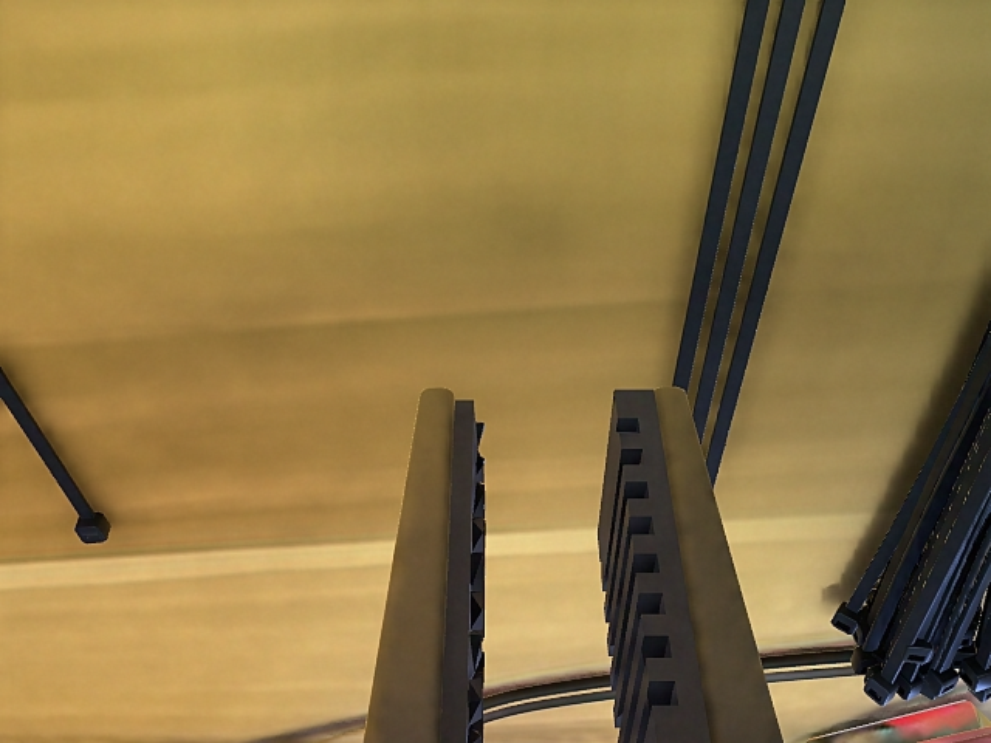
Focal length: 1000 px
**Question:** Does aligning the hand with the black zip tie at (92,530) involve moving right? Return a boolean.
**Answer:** false

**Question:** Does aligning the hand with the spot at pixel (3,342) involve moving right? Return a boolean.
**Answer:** false

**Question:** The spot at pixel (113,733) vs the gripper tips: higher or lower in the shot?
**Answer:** lower

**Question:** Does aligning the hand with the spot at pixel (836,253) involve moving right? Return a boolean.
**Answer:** true

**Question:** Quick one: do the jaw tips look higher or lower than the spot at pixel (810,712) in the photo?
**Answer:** higher

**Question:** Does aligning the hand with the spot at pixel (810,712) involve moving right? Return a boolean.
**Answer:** true

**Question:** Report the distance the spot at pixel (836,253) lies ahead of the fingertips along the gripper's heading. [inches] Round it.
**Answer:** ~2 inches

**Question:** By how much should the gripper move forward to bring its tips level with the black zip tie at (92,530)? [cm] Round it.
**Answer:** ~5 centimetres

